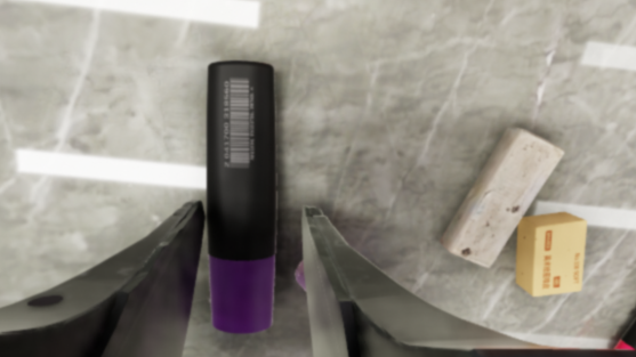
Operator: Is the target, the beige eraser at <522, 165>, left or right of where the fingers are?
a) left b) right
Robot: b)
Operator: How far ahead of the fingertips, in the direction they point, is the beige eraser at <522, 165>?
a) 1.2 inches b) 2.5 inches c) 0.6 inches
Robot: c)
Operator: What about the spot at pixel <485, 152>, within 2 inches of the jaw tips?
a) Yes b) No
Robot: b)
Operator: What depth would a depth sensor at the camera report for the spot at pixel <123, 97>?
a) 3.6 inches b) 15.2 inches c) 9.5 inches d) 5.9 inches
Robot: d)
